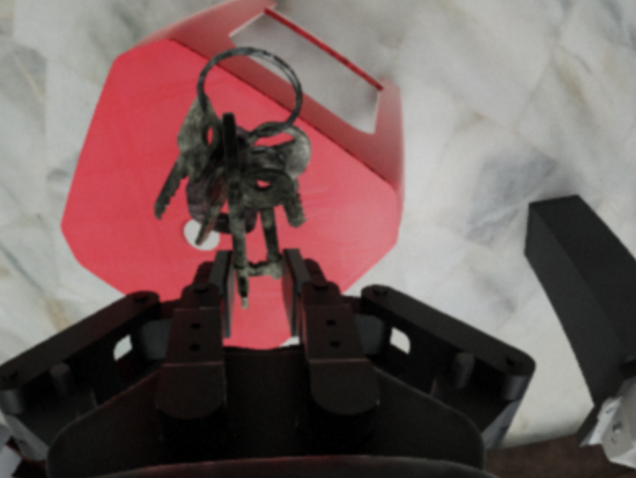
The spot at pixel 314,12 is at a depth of 57.6 centimetres.
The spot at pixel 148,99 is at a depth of 24.8 centimetres.
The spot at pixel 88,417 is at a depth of 5.5 centimetres.
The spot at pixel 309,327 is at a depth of 8.4 centimetres.
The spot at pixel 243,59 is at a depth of 26.9 centimetres.
